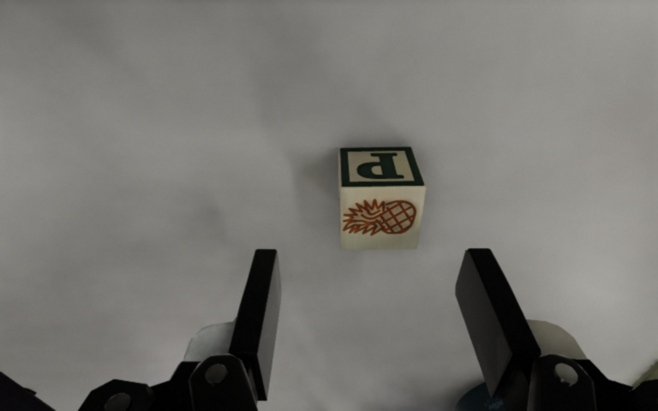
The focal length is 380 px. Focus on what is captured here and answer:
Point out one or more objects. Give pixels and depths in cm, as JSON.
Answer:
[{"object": "small wooden block", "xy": [368, 176], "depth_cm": 13.5}]

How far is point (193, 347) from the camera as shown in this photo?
9.3 centimetres

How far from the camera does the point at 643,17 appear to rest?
0.126 meters

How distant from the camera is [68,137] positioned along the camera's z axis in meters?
0.153

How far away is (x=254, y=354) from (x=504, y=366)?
60 mm

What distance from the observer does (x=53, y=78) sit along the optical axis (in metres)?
0.139

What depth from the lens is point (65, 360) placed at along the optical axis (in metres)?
0.245

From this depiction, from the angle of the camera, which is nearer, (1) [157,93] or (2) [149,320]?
(1) [157,93]

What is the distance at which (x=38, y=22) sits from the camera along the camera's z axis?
12.8 cm

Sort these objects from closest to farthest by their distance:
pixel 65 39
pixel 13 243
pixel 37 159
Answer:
1. pixel 65 39
2. pixel 37 159
3. pixel 13 243

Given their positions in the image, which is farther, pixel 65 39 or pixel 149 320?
pixel 149 320

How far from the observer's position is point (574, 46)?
0.432 feet

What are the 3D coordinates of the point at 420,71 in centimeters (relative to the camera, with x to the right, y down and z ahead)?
(3.3, -4.8, 13.7)

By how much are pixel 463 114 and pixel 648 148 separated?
0.258 feet

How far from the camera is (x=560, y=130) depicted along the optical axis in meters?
0.150

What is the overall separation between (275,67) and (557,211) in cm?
13.8

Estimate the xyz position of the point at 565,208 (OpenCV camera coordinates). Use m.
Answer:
(0.106, 0.001, 0.172)

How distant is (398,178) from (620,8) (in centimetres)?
9.0
